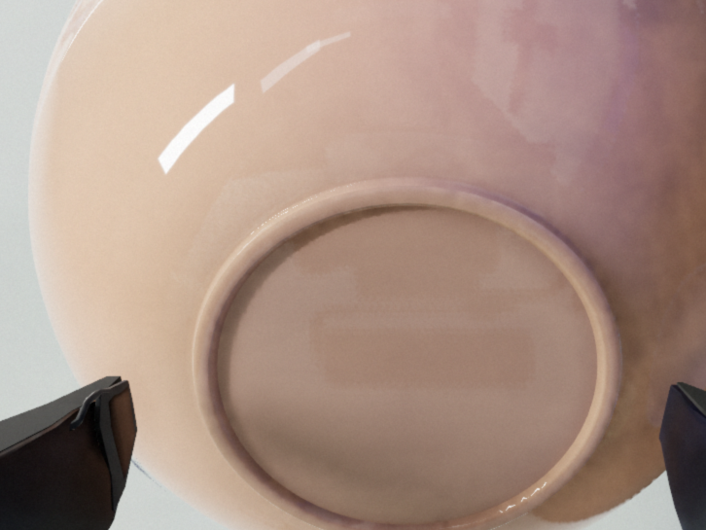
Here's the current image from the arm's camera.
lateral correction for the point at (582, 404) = Right
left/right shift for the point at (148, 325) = Left by 3.6 centimeters
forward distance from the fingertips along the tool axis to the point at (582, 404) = 0.7 centimeters
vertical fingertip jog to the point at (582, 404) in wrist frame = Down by 0.7 centimeters
